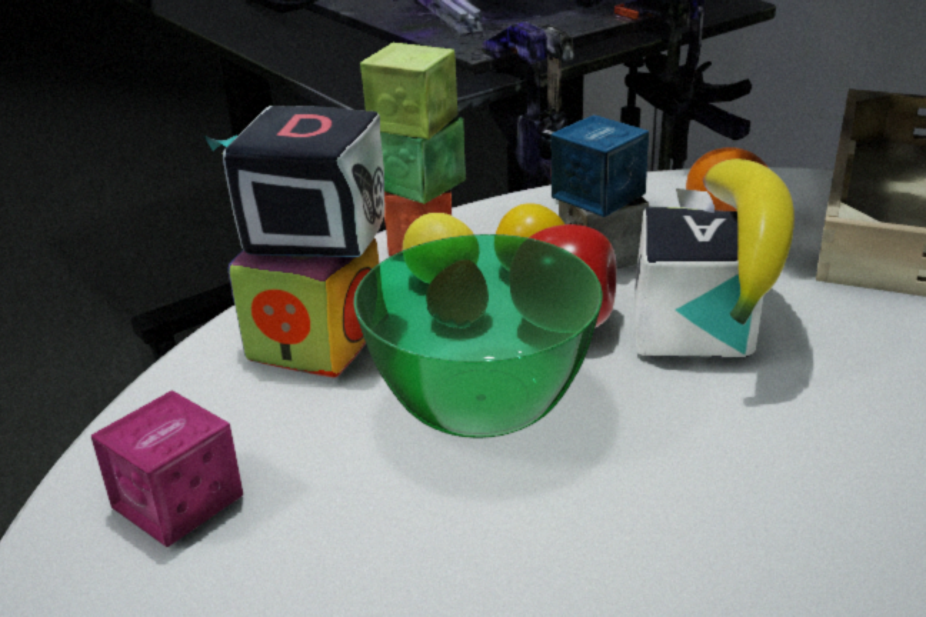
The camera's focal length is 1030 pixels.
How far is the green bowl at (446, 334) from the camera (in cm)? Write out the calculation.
Real size ~ 14.5 cm
Endpoints: (377, 367), (602, 292)
Size in pixels = sqrt((602 - 377)**2 + (367 - 292)**2) = 237 px
Distance from the camera = focal length * real size / size in pixels = 1030 * 14.5 / 237 = 63.0 cm
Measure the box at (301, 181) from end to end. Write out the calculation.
Real size ~ 10.7 cm
Endpoints: (227, 181), (384, 181)
Size in pixels = 384 - 227 = 157 px
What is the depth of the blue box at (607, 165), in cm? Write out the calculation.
Real size ~ 7.4 cm
Endpoints: (551, 165), (647, 165)
Size in pixels = 647 - 551 = 96 px
Distance from the camera = focal length * real size / size in pixels = 1030 * 7.4 / 96 = 79.4 cm
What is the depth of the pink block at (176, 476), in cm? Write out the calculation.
Real size ~ 7.4 cm
Endpoints: (138, 408), (202, 523)
Size in pixels = sqrt((202 - 138)**2 + (523 - 408)**2) = 132 px
Distance from the camera = focal length * real size / size in pixels = 1030 * 7.4 / 132 = 57.7 cm
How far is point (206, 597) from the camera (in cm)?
53.1
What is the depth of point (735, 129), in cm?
114.9
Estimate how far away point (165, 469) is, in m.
0.544
